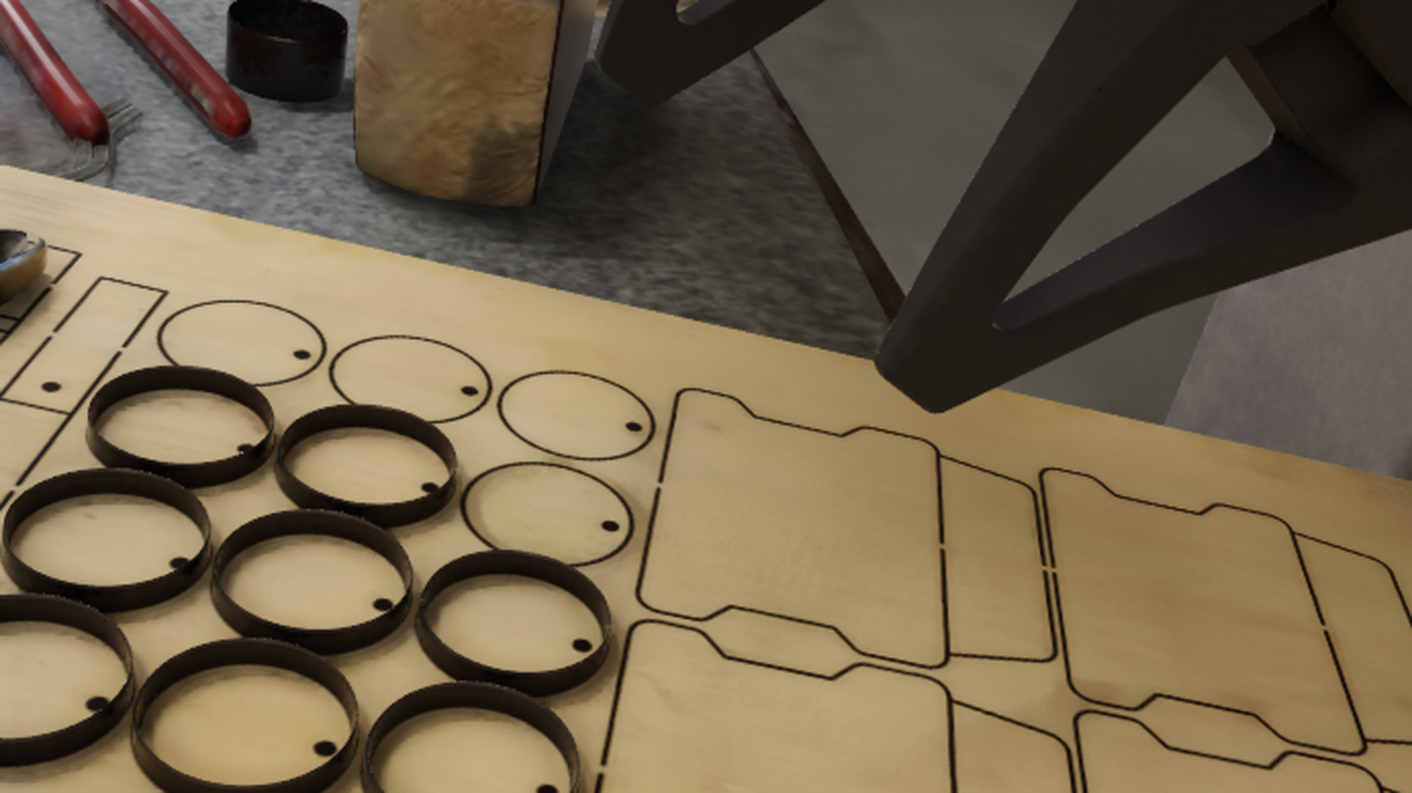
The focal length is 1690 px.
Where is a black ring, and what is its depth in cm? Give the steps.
Position in the image: (268, 62)
Endpoints: (227, 43), (347, 53)
Span in pixels = sqrt((347 - 227)**2 + (53 - 43)**2) = 120 px
True span ~ 4.2 cm
Distance = focal length * true span / span in pixels = 1690 * 4.2 / 120 = 59.1 cm
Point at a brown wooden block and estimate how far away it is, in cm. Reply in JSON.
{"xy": [493, 54], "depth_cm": 54.7}
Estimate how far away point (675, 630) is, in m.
0.395
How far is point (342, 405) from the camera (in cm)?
42.6
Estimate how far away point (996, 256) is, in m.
0.211
